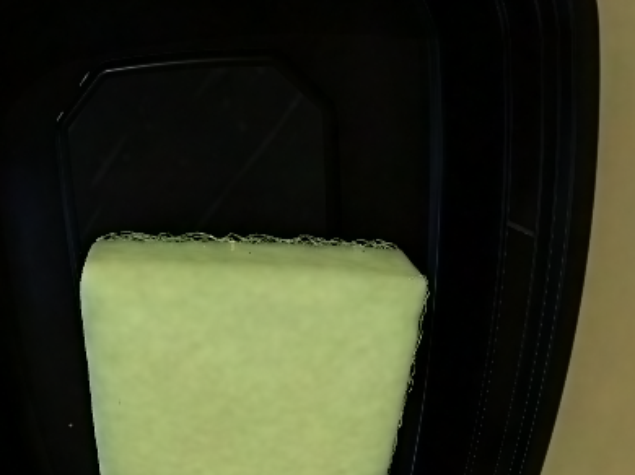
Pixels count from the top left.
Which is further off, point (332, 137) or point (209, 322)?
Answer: point (332, 137)
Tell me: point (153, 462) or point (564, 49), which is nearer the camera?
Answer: point (564, 49)
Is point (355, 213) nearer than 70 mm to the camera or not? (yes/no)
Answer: no
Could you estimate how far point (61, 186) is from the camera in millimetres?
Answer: 134 mm
